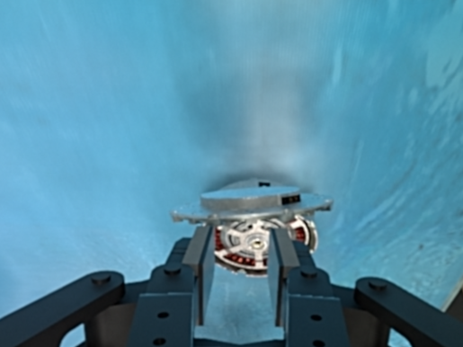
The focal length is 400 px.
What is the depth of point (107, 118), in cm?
27.8
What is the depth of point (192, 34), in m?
0.23
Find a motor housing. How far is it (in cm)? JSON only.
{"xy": [241, 210], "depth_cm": 20.4}
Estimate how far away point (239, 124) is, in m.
0.28
